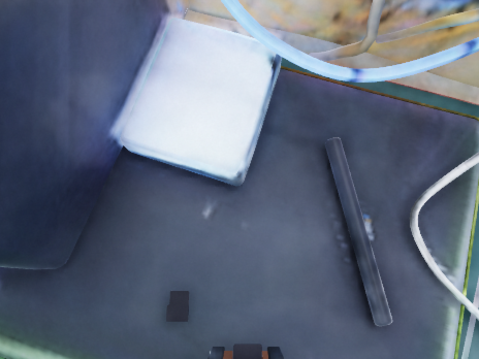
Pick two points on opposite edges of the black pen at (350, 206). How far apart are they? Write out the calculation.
True span ≈ 9.8 cm
Endpoints: (332, 138), (384, 325)
Span in pixels = √((384 − 332)² + (325 − 138)²) = 194 px
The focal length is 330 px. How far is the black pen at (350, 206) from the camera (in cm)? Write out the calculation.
Distance from the camera = focal length × true span / span in pixels = 330 × 9.8 / 194 = 16.7 cm
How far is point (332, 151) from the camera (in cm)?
17.7
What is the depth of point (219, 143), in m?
0.170
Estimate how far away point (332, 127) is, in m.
0.189
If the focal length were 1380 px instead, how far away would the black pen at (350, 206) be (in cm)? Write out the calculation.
Distance from the camera = focal length × true span / span in pixels = 1380 × 9.8 / 194 = 69.7 cm
